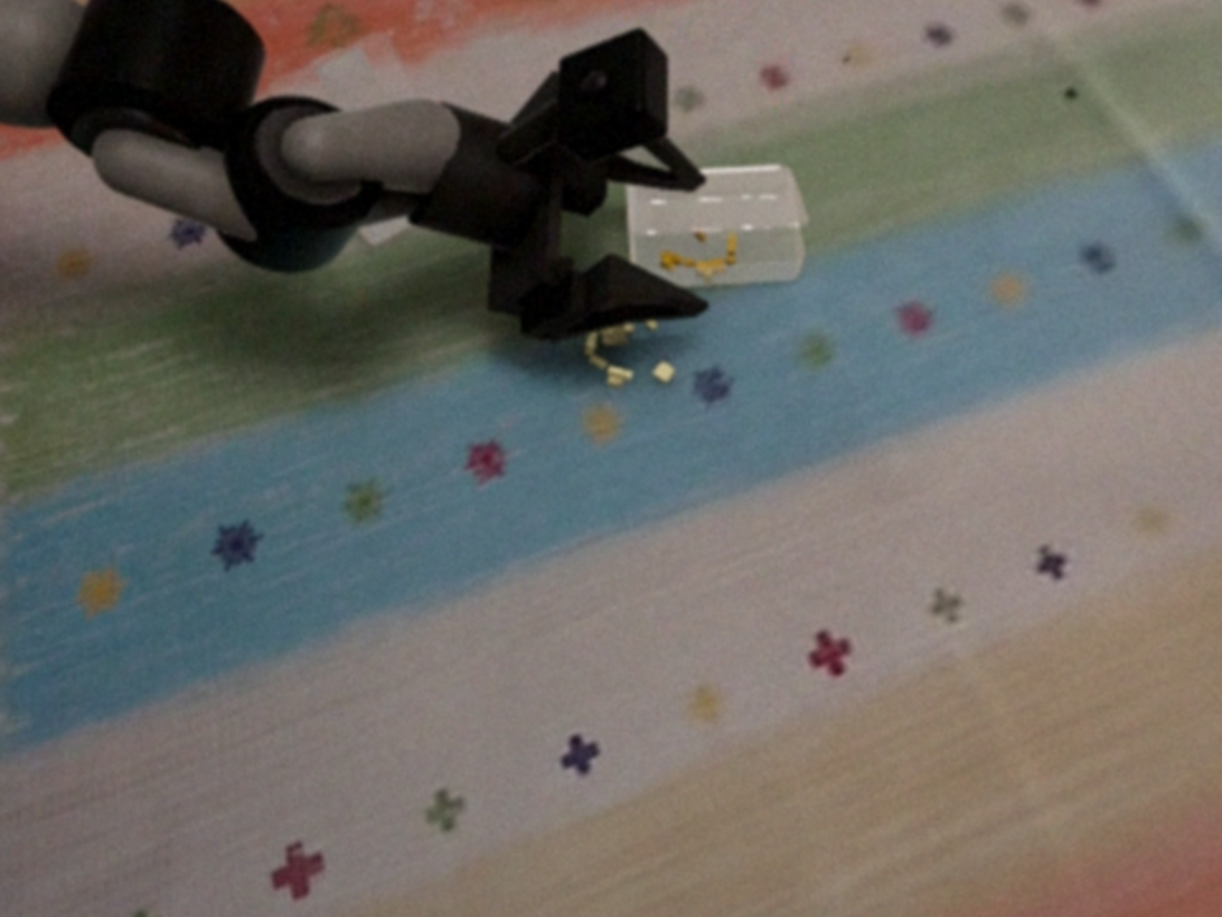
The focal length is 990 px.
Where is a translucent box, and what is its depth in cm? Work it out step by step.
Pixel: (776, 242)
Edges: (630, 232), (807, 221)
Apparent span = sqrt((807 - 630)^2 + (232 - 221)^2) = 177 px
Physical span ≈ 9.3 cm
Distance = focal length * physical span / apparent span = 990 * 9.3 / 177 = 52.0 cm
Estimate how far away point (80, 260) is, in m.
0.54
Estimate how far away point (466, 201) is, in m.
0.42
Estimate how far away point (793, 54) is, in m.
0.64
